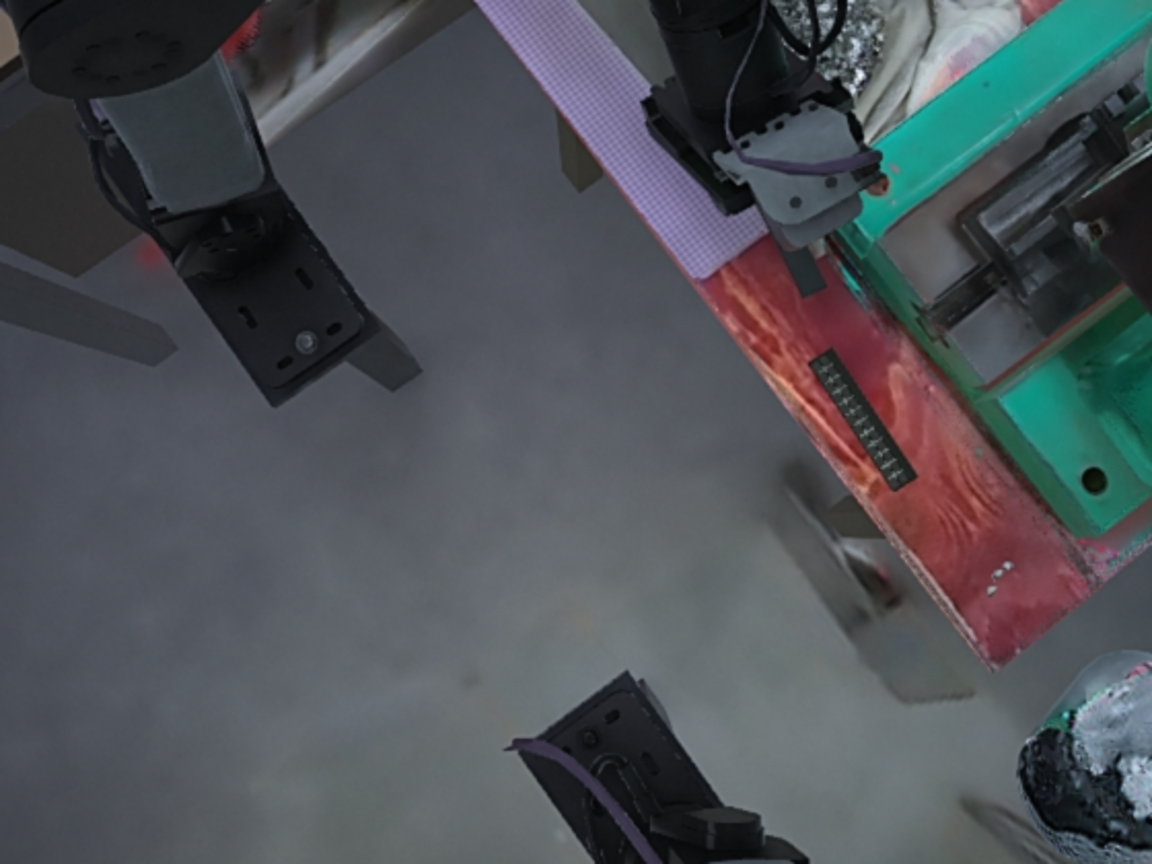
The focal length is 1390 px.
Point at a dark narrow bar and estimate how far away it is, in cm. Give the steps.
Location: (846, 393)
Endpoints: (820, 356), (906, 485)
Apparent size = sqrt((906 - 820)^2 + (485 - 356)^2) = 155 px
Physical size: about 9.3 cm
Distance from the camera = focal length * physical size / apparent size = 1390 * 9.3 / 155 = 83.4 cm
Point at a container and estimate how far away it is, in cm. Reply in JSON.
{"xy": [1148, 790], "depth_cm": 115.5}
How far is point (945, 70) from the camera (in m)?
0.848
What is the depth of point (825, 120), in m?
0.677
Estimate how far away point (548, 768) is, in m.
0.804
